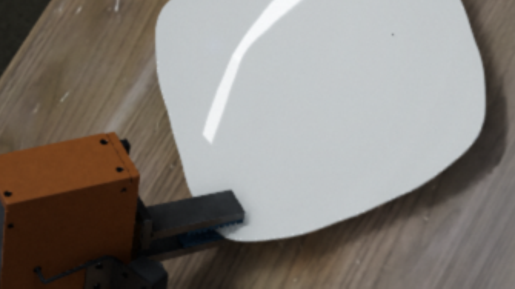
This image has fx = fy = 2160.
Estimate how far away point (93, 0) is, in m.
1.597
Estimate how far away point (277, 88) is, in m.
1.473
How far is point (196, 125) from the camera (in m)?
1.474
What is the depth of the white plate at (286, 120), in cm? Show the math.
Actual size ≈ 21.7 cm
Edge pixels: (174, 136), (468, 18)
Apparent size = √((468 - 174)² + (136 - 18)²) = 317 px
Distance from the camera = focal length · actual size / apparent size = 2160 · 21.7 / 317 = 147.9 cm
